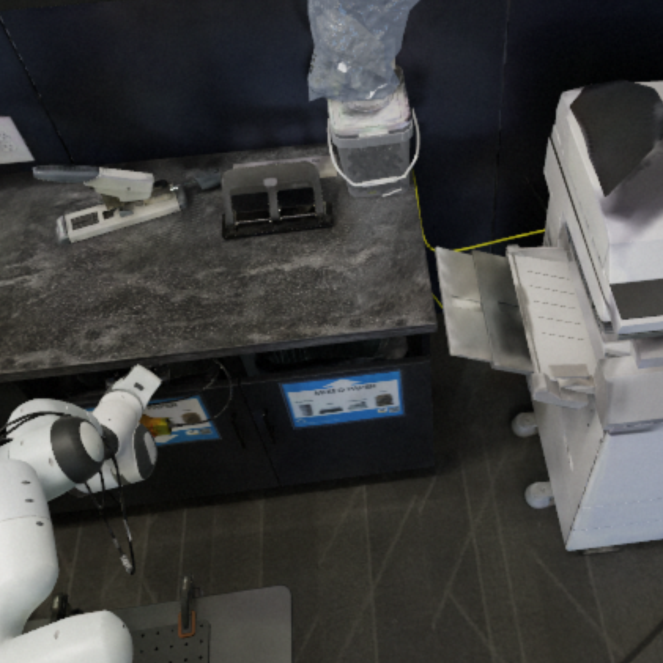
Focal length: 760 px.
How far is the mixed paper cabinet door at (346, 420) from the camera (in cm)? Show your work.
Actual size: about 45.3 cm
Edges: (260, 431), (432, 411)
Apparent size = sqrt((432 - 260)^2 + (431 - 411)^2) = 173 px
Depth = focal length * actual size / apparent size = 760 * 45.3 / 173 = 199.0 cm
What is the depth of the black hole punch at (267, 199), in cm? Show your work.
Actual size: about 23.5 cm
Edges: (223, 204), (322, 194)
Apparent size = sqrt((322 - 223)^2 + (204 - 194)^2) = 100 px
Depth = focal length * actual size / apparent size = 760 * 23.5 / 100 = 178.6 cm
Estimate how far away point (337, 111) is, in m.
1.787
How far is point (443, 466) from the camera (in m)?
2.376
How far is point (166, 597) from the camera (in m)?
2.142
